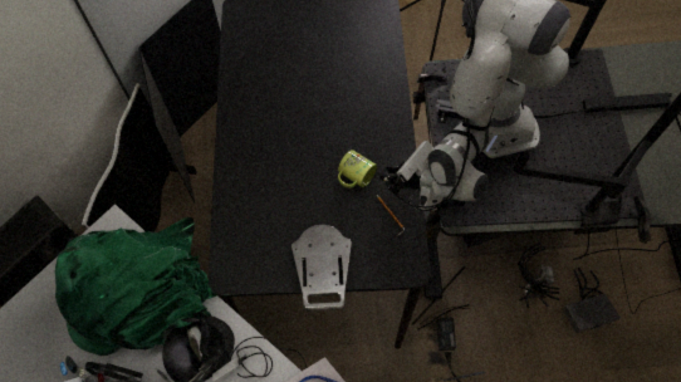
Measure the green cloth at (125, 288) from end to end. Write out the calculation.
Physical size ≈ 44.8 cm
Opposite edges: (55, 299), (207, 277)
Size in pixels = √((207 − 55)² + (299 − 277)²) = 154 px
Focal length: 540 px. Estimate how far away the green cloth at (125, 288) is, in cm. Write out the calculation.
Depth = focal length × physical size ÷ size in pixels = 540 × 44.8 ÷ 154 = 157.1 cm
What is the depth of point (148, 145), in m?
2.560
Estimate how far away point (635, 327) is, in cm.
225.5
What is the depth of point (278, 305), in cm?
247.8
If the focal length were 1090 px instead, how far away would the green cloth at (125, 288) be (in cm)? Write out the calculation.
Depth = focal length × physical size ÷ size in pixels = 1090 × 44.8 ÷ 154 = 317.1 cm
